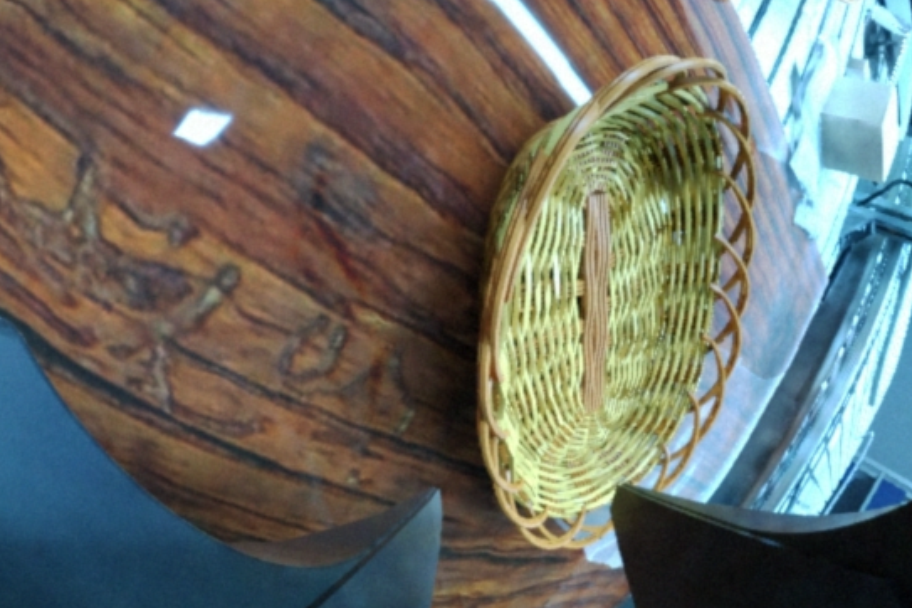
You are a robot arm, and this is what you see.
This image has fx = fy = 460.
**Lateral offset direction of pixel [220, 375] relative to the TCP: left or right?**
left

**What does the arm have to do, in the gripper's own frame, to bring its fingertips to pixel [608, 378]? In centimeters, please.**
4.7 to the right; 3.4 down; 9.7 forward

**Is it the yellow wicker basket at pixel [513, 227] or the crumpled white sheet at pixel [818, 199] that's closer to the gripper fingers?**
yellow wicker basket

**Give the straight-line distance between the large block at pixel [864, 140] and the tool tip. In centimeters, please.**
36.3

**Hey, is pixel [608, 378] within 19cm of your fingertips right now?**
yes

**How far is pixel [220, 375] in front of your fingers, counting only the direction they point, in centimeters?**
2.4

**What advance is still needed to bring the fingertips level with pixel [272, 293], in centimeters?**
3.7

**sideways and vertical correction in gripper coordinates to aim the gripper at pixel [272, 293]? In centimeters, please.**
7.4 to the left; 4.2 up

